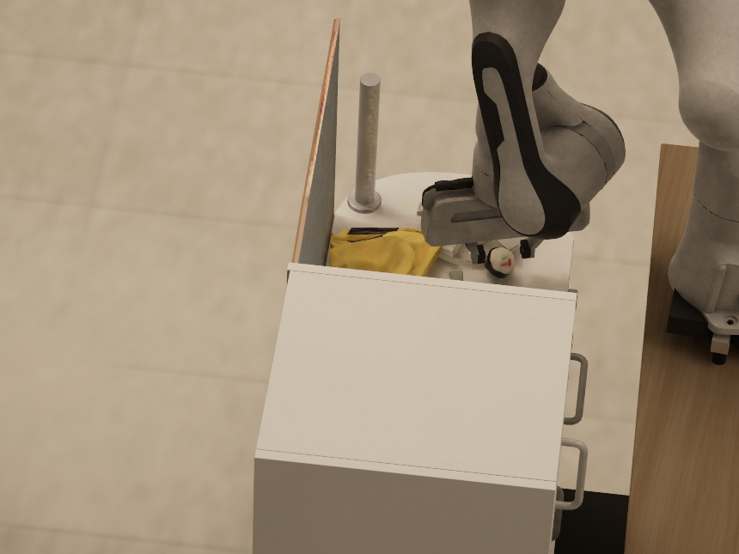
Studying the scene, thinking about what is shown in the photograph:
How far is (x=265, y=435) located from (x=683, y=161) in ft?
3.04

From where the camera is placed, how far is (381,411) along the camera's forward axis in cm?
383.4

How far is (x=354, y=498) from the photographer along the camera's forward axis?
380.7cm

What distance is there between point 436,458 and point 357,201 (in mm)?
853

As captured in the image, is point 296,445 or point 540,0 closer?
point 296,445

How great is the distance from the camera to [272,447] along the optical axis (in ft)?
12.44

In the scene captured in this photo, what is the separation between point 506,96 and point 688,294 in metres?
0.32

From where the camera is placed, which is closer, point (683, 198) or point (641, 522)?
point (641, 522)

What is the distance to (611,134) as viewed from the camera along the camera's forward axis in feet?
14.05

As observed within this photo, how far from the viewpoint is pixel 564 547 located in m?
4.87

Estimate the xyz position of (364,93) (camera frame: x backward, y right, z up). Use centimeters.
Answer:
(-446.2, -0.6, 22.0)

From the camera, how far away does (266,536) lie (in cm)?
386.2

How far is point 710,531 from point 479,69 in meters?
0.58

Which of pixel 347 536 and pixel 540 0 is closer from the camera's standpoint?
pixel 347 536

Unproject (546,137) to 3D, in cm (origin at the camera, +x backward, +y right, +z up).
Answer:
(-426.4, 20.3, 15.9)

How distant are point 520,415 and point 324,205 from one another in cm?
65.3

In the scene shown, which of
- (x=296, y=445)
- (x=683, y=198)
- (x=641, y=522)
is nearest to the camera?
(x=296, y=445)

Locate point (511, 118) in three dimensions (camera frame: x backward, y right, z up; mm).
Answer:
(-4182, 160, 177)

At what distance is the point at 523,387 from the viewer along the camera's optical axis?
3.87 m

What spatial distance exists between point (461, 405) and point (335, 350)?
15.0 cm

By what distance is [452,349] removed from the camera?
3.90 metres

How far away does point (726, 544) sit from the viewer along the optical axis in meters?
4.08

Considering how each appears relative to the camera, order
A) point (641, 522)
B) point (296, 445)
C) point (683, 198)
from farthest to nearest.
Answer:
point (683, 198) > point (641, 522) > point (296, 445)
